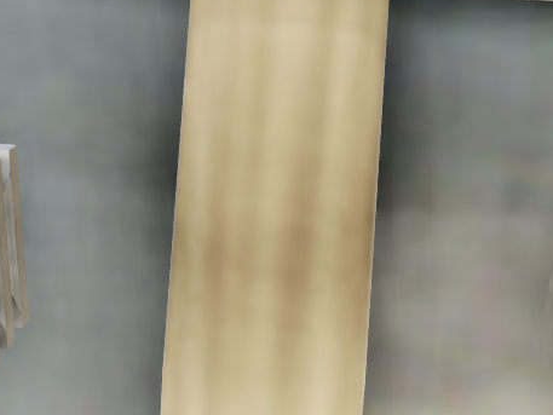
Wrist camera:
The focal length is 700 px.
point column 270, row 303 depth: 8 centimetres.
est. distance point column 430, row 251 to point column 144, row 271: 4 centimetres.
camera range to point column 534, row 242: 10 centimetres.
